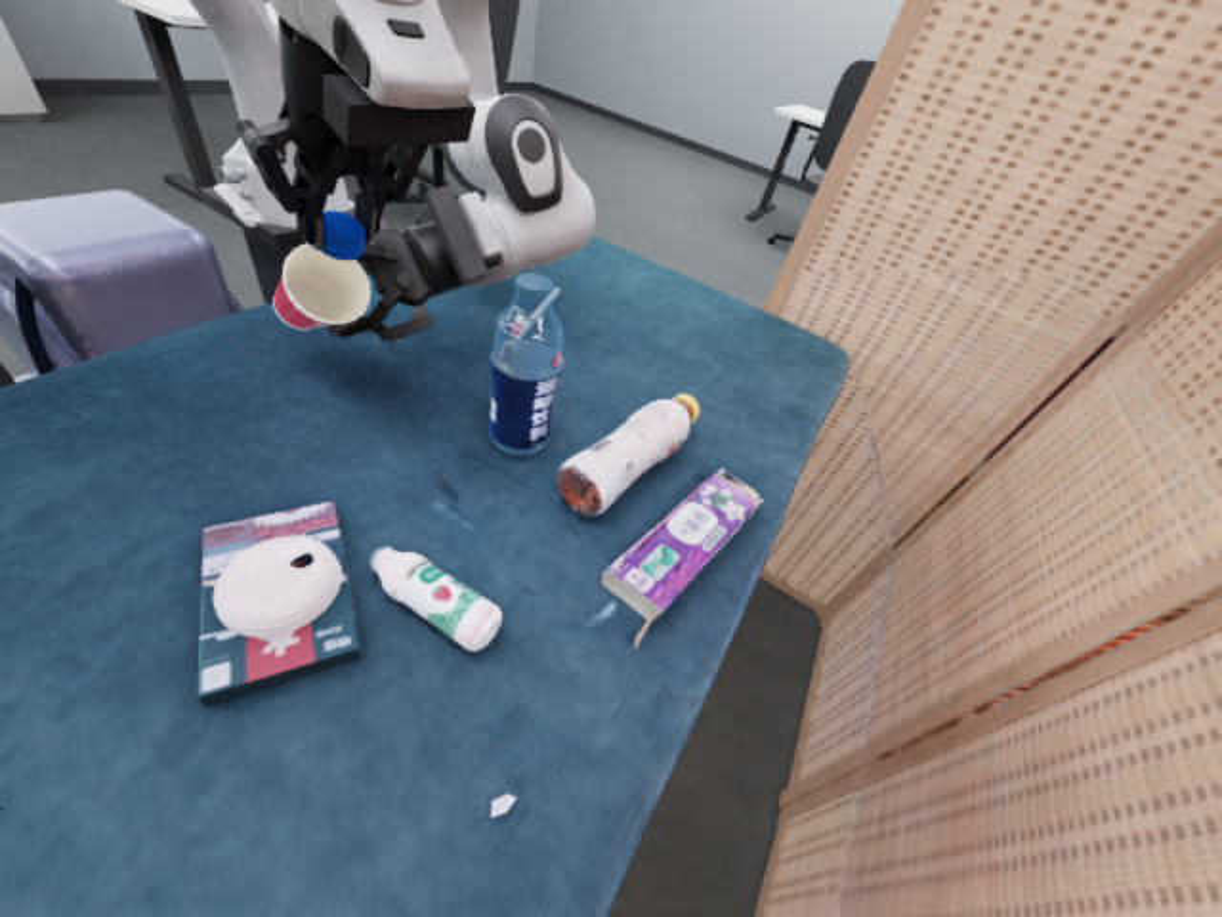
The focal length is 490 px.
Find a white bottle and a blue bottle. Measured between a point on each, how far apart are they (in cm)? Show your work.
White bottle: pixel (640, 438), depth ≈ 53.1 cm
Blue bottle: pixel (516, 348), depth ≈ 45.5 cm
Offset across the image ≈ 14.5 cm
Depth offset = 53.1 − 45.5 = 7.6 cm
Distance = √(offset across the image² + depth offset²) = √(14.5² + 7.6²) = 16.4 cm
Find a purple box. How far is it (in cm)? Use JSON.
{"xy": [724, 505], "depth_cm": 51.9}
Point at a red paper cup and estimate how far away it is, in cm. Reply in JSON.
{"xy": [340, 289], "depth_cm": 55.2}
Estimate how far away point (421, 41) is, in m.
0.29
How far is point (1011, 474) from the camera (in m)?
0.84
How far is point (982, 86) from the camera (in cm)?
68.3
